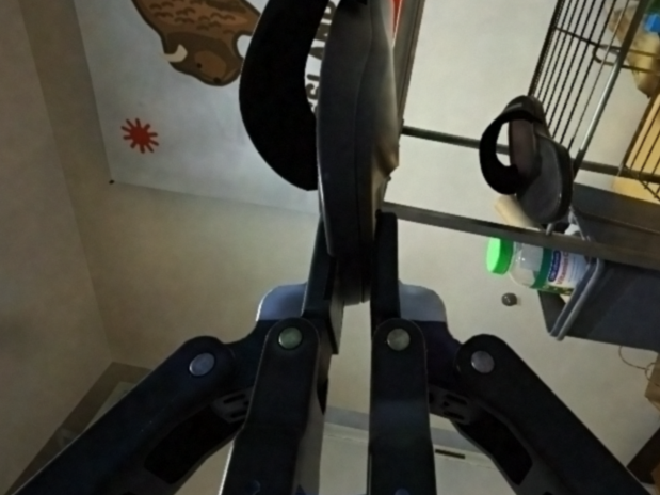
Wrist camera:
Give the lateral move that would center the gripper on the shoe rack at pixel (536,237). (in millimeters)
Right: 180 mm.
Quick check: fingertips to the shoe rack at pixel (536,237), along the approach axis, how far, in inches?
9 in.
